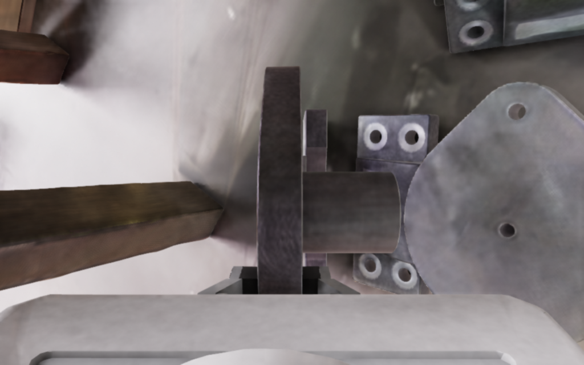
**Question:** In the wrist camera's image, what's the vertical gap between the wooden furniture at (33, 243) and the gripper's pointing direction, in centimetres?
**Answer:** 0.6 cm up

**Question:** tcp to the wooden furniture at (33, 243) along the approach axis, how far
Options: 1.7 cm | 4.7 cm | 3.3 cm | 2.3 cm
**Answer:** 3.3 cm

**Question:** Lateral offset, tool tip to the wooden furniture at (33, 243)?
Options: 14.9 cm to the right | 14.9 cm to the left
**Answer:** 14.9 cm to the left

